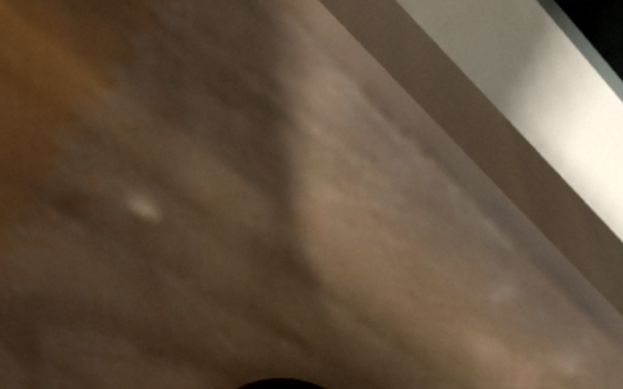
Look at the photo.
Prompt: Quick one: depth of pixel (140,127)? Answer in a sentence.
Response: Pixel (140,127) sits about 0.122 m away.

Prompt: If you measured straight from pixel (456,113) to pixel (191,245) with a ruler, what would you get? Tell me briefly.
Response: About 0.033 m.

Prompt: At what distance from the camera does pixel (457,90) appear? Tell me briefly.
Response: Depth: 0.141 m.

